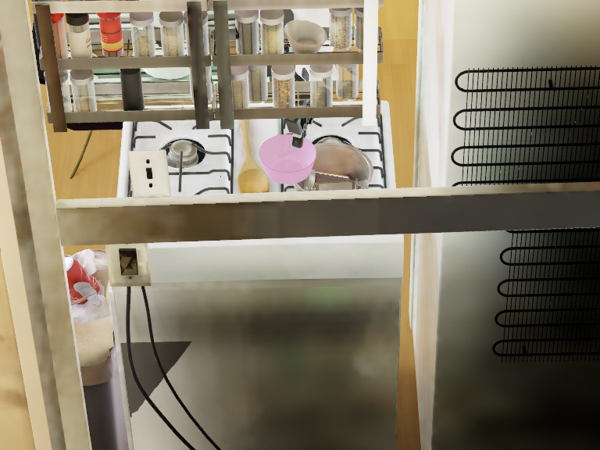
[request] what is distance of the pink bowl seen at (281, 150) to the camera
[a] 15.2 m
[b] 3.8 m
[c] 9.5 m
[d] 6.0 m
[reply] b
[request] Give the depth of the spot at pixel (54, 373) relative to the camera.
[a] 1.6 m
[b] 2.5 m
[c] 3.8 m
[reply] c
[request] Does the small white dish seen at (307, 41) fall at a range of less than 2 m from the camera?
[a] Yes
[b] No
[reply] b
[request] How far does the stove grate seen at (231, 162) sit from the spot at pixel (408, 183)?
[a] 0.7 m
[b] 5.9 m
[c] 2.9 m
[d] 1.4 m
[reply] d
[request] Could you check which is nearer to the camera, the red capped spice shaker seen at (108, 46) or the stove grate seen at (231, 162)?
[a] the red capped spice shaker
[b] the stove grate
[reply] a
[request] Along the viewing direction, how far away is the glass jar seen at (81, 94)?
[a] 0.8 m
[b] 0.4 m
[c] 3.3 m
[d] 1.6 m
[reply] c
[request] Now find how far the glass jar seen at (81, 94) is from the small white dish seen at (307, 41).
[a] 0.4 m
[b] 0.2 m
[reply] a
